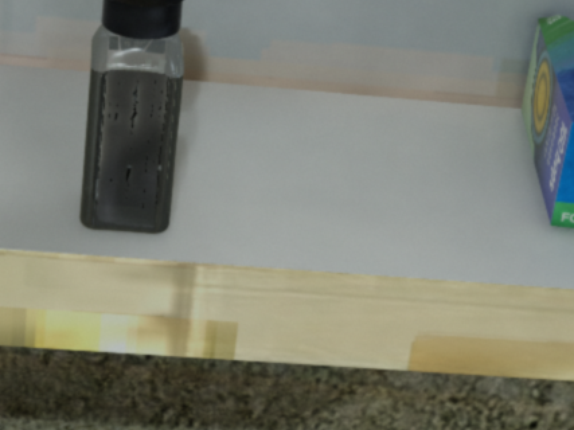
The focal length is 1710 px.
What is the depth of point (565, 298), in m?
1.071
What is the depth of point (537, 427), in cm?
145.6
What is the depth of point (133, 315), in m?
1.045
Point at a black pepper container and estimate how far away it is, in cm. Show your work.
Pixel: (124, 188)
Endpoints: (86, 126), (177, 132)
Span in the image = sqrt((177 - 86)^2 + (132 - 126)^2) = 91 px
Real span: about 5.4 cm
Depth = focal length * real span / span in the image = 1710 * 5.4 / 91 = 101.5 cm
